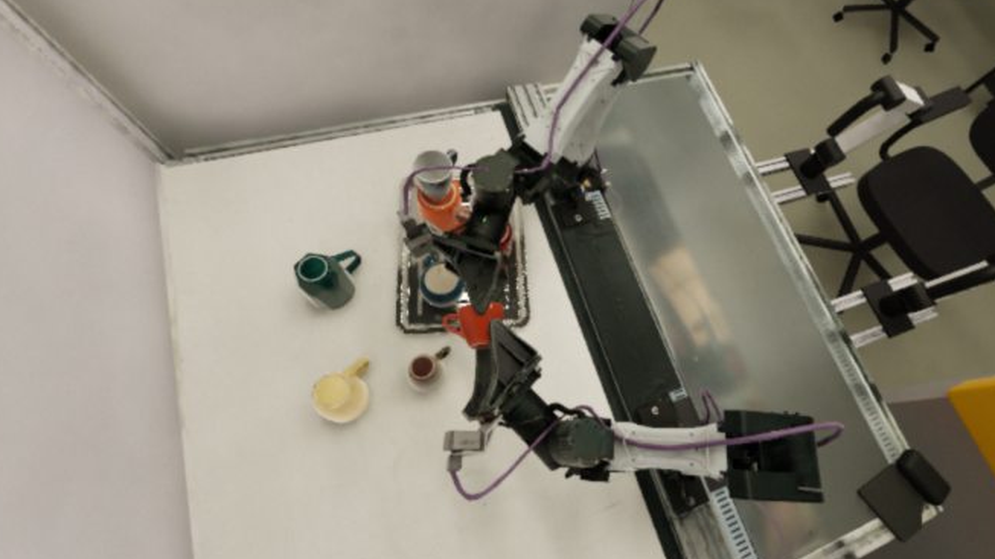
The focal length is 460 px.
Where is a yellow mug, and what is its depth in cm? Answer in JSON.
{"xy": [335, 405], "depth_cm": 72.2}
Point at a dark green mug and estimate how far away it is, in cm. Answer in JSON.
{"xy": [329, 276], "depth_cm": 78.6}
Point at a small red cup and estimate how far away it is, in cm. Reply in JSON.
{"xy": [477, 328], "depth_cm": 62.2}
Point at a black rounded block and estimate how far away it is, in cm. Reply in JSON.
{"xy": [927, 479], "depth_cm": 91.2}
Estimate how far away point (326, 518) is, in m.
0.753
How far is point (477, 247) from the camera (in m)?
0.660
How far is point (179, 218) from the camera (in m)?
0.885
